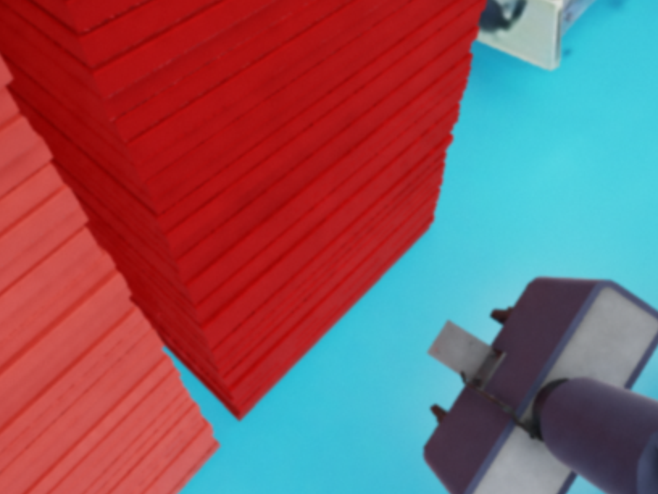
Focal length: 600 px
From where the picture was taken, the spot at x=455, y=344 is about forty-one centimetres away.
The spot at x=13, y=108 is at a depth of thirty-seven centimetres.
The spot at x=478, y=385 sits thirty-nine centimetres from the camera.
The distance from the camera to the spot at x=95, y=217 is seventy-nine centimetres.
